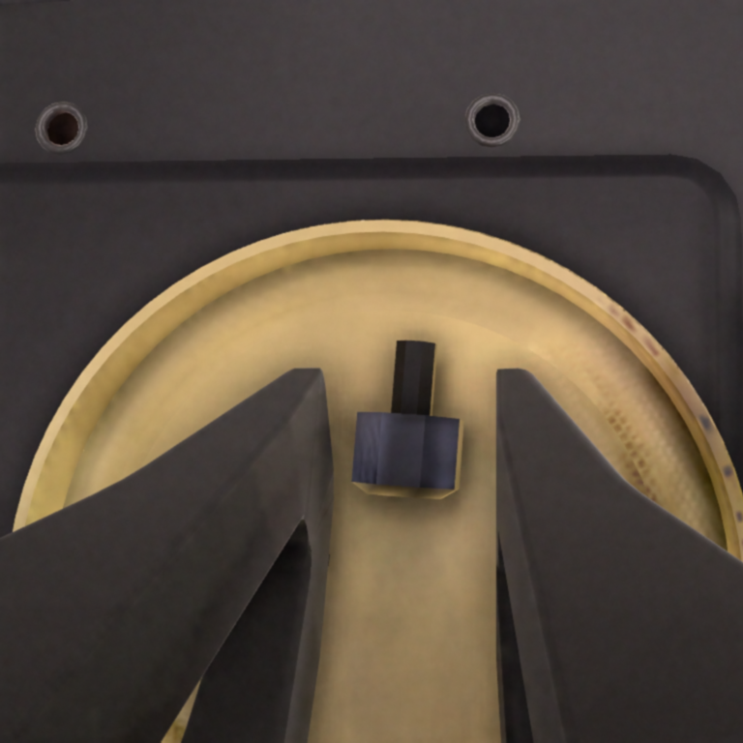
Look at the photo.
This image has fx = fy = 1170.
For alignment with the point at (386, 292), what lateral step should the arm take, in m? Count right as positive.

-0.003

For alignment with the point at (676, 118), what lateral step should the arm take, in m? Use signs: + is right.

+0.026

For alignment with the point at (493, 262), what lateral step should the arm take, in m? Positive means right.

+0.007

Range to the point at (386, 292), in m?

0.117

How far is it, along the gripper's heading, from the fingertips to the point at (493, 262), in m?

0.013

